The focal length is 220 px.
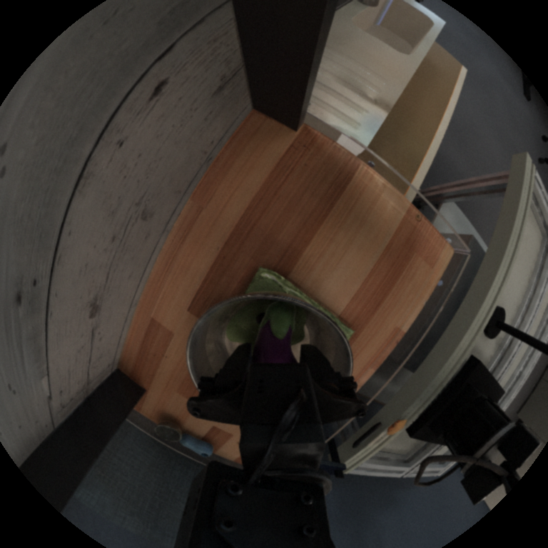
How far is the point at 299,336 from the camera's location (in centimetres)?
18.7

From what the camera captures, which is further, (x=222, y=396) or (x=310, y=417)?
(x=222, y=396)

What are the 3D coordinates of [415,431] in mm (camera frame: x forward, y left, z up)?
(219, -207, -230)

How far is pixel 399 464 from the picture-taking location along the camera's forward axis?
268mm

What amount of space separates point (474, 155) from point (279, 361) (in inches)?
46.96

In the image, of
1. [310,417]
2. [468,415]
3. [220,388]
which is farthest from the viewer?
[468,415]

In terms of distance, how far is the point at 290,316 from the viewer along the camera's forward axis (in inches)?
5.92

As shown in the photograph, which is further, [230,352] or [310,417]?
[230,352]

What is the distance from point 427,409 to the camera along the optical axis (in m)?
0.227

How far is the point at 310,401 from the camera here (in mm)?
72

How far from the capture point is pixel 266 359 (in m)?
0.149

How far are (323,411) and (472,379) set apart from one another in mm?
284

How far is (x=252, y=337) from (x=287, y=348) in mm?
44

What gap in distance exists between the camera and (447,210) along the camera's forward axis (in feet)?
1.599

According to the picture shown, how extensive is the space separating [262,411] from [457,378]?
32.0cm

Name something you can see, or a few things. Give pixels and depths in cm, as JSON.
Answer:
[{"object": "kitchen furniture", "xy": [442, 130], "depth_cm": 22.2}]

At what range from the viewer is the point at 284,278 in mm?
181

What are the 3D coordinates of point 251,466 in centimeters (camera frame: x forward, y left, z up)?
(5.7, 0.8, -6.8)
